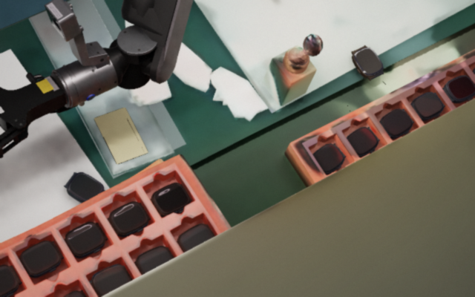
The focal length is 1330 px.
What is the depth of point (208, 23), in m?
2.163
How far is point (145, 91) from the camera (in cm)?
207.8
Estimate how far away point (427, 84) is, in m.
2.171
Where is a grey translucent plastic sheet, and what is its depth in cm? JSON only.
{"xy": [159, 143], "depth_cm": 204.4}
